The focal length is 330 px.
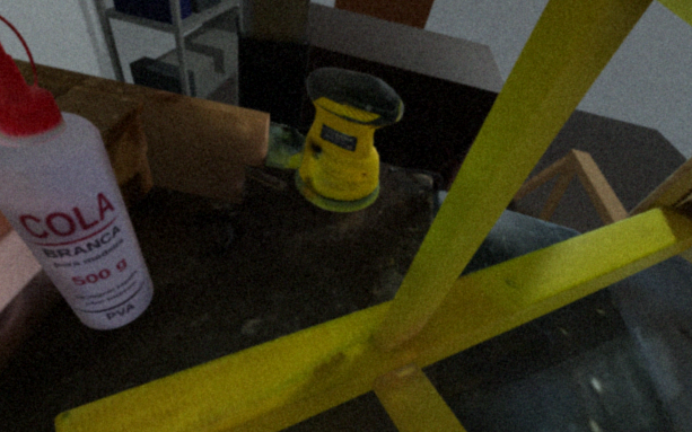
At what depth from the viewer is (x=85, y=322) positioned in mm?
254

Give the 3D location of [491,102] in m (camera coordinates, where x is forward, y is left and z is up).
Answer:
(1.068, -0.452, 0.363)

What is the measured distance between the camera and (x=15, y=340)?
0.755 feet

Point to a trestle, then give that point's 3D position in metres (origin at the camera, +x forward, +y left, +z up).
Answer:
[588, 176], at (1.455, -0.991, 0.170)

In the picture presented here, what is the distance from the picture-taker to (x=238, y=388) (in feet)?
0.723

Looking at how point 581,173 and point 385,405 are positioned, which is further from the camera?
point 581,173

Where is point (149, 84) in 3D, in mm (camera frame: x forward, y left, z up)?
(1718, 1111, 746)

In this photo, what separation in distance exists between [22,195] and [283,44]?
551mm

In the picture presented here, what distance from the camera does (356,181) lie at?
0.406 metres

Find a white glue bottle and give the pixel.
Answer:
(108, 269)

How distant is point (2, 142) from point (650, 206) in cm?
67.3

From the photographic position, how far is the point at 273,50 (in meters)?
0.603

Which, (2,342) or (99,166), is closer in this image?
(99,166)

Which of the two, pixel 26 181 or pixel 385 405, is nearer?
pixel 26 181

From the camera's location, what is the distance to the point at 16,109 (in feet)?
0.461

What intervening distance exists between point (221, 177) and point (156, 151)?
0.250ft

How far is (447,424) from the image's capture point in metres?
0.250

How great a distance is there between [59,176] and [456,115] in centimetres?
113.1

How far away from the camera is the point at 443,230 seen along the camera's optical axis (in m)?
0.188
